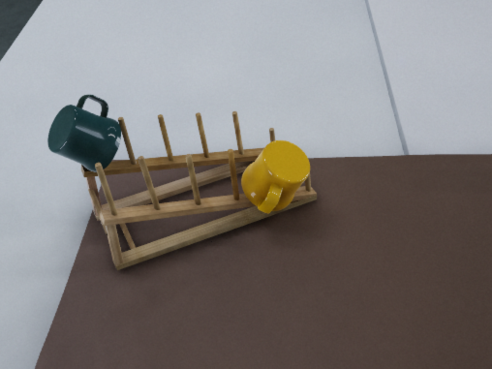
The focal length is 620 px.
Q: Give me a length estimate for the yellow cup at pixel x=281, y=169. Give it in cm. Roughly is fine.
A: 10 cm, roughly.
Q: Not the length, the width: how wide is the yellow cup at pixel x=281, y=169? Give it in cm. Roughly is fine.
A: About 7 cm.
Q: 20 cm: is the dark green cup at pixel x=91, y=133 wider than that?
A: No.
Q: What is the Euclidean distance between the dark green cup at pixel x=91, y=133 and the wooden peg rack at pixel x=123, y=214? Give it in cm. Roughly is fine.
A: Best guess: 11 cm.
